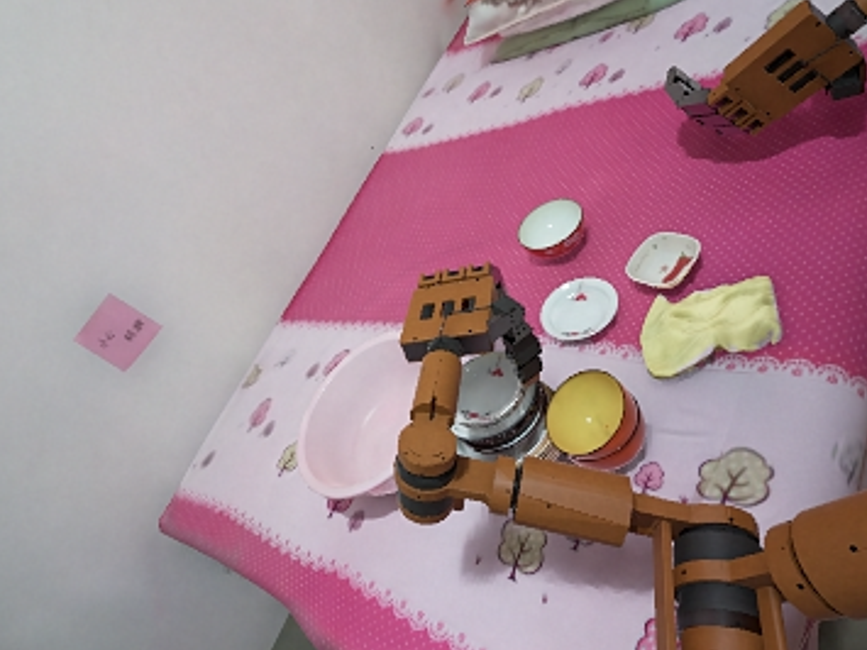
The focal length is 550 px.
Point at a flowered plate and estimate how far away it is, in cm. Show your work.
Position in the image: (562, 311)
Edge pixels: (542, 309), (617, 309)
Span in pixels = 617 - 542 = 75 px
Actual span ~ 13.3 cm
Distance = focal length * actual span / span in pixels = 550 * 13.3 / 75 = 97.5 cm
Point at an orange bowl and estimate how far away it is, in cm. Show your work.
Position in the image: (582, 421)
Edge pixels: (557, 449), (622, 384)
Span in pixels = sqrt((622 - 557)**2 + (449 - 384)**2) = 92 px
Actual span ~ 13.1 cm
Distance = focal length * actual span / span in pixels = 550 * 13.1 / 92 = 78.3 cm
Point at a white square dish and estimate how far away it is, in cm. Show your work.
Position in the image: (650, 260)
Edge pixels: (649, 285), (676, 232)
Span in pixels = sqrt((676 - 649)**2 + (285 - 232)**2) = 59 px
Actual span ~ 9.8 cm
Distance = focal length * actual span / span in pixels = 550 * 9.8 / 59 = 91.4 cm
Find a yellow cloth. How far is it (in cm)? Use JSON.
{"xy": [736, 321], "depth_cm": 80.8}
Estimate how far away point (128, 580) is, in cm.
139.9
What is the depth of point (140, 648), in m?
1.435
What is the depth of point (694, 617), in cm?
47.3
